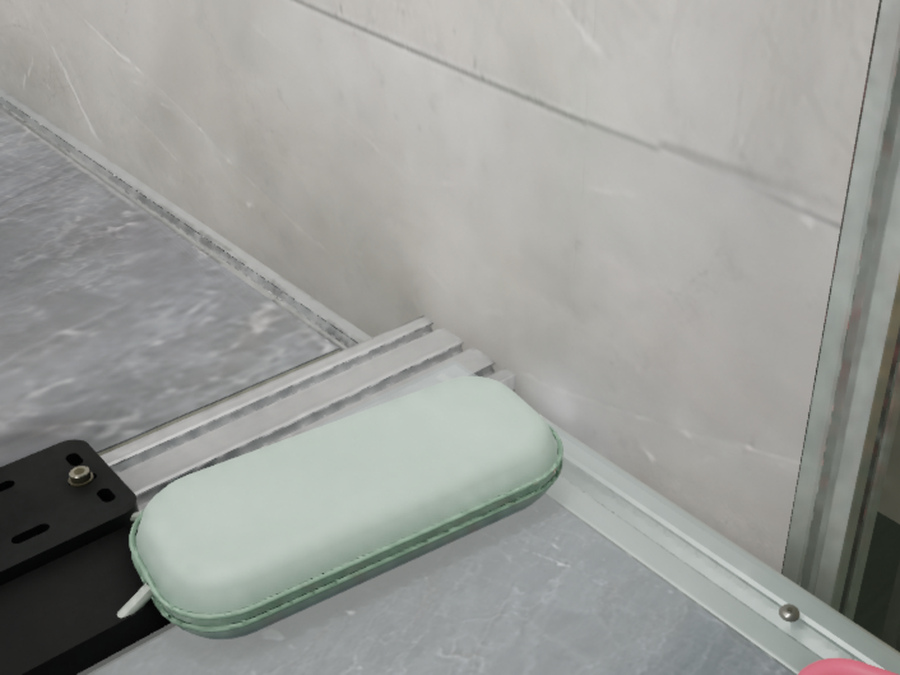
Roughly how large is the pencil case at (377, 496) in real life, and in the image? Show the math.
Physical size ≈ 19.5 cm
Edges: (143, 582), (555, 431)
Size in the image = √((555 − 143)² + (582 − 431)²) = 439 px
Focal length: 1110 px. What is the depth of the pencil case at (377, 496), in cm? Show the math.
Depth = focal length × physical size ÷ size in the image = 1110 × 19.5 ÷ 439 = 49.3 cm
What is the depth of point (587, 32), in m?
0.526
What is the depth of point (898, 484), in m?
0.657
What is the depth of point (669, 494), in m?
0.598
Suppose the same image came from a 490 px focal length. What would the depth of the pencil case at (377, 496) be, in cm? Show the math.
Depth = focal length × physical size ÷ size in the image = 490 × 19.5 ÷ 439 = 21.8 cm
